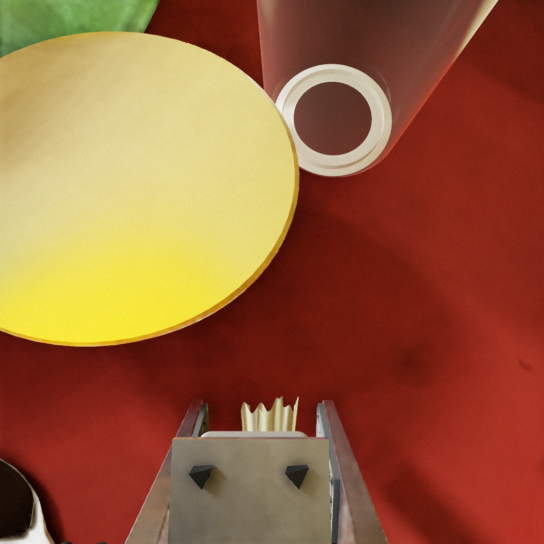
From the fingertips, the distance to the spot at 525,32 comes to 243 mm.
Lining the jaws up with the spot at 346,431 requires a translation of 39 mm to the right and 17 mm down.
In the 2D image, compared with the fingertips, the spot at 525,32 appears higher.
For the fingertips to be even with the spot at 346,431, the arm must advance 25 mm.
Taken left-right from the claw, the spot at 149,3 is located 61 mm to the left.
